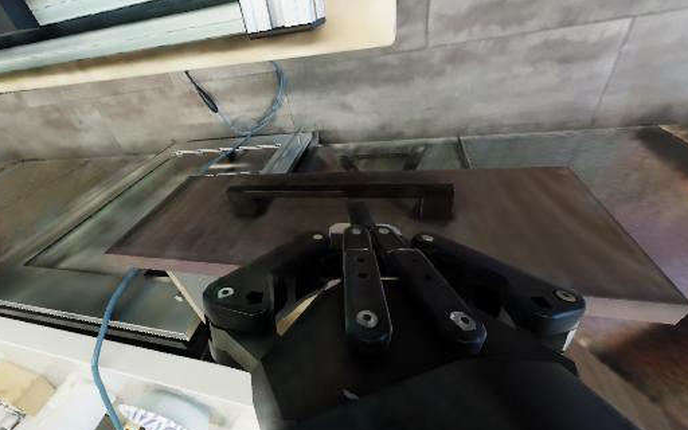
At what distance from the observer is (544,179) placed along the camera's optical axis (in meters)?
0.28

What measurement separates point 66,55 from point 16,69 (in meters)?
0.06

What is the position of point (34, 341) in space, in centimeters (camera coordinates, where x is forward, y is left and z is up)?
(44.1, 55.3, -22.3)

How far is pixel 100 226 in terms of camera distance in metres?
0.63

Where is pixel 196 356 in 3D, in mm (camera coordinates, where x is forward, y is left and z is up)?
(430, 241, -225)

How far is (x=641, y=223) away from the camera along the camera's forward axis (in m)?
0.53

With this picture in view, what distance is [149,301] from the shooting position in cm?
43.4

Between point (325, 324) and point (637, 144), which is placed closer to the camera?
point (325, 324)

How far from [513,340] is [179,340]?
0.46 m

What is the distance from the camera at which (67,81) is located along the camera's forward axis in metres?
0.23

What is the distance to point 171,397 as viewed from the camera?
1.247 ft

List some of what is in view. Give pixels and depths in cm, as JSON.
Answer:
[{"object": "patterned paper bowl", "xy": [192, 419], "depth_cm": 37.8}, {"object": "dark blue cable", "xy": [98, 382], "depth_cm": 39.3}]

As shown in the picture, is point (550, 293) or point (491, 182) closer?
point (550, 293)

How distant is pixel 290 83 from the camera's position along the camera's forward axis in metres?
0.92

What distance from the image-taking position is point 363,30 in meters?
0.17

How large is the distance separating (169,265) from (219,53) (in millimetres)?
198

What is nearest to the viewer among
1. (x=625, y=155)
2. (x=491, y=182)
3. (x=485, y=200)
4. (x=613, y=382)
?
(x=485, y=200)

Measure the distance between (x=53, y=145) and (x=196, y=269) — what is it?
1.80m
